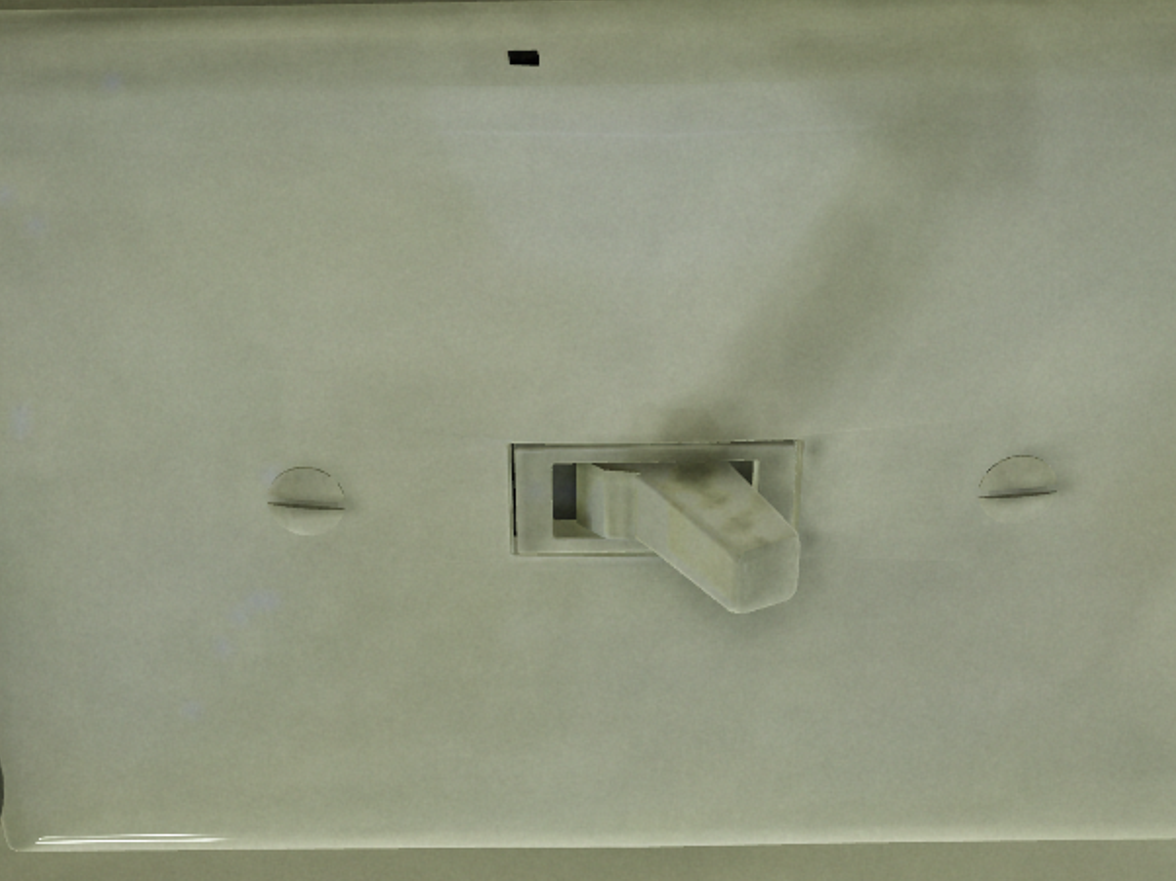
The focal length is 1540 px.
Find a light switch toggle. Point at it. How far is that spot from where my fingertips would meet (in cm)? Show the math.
Where the fingertips would meet: at (718, 538), depth ≈ 9.7 cm
Light switch toggle: at (727, 516), depth ≈ 12.1 cm
Forward = object depth − fingertip depth = 12.1 − 9.7 = 2.4 cm
Right of the fingertips ≈ 0.4 cm
Down from the fingertips ≈ 0.1 cm
Total distance = √(forward² + right² + down²) = √(2.4² + 0.4² + 0.1²) = 2.4 cm
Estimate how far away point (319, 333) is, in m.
0.12
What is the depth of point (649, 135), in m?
0.11
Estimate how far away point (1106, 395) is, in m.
0.13
